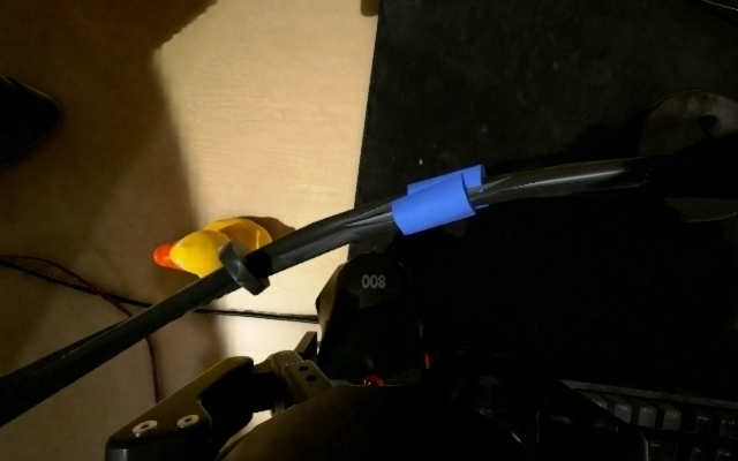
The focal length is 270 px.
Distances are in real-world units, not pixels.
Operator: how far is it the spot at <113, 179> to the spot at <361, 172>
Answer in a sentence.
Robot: Measured point to point, the spot at <113, 179> and the spot at <361, 172> are 23.9 centimetres apart.
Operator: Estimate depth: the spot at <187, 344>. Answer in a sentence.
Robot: The distance between the lens and the spot at <187, 344> is 25.2 centimetres.
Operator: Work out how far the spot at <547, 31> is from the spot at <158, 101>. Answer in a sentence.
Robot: Measured in 3D, the distance from the spot at <547, 31> to the spot at <158, 101> is 38.8 centimetres.
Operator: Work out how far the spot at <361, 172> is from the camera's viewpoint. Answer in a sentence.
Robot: The spot at <361, 172> sits 26.4 centimetres from the camera.
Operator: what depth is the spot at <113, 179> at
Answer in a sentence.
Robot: The spot at <113, 179> appears at a camera distance of 26.4 centimetres.
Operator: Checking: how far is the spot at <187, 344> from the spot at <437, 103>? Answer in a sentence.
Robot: The spot at <187, 344> and the spot at <437, 103> sit about 32.8 centimetres from each other.
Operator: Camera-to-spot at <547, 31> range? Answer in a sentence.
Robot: The spot at <547, 31> lies at roughly 26.9 centimetres from the camera.
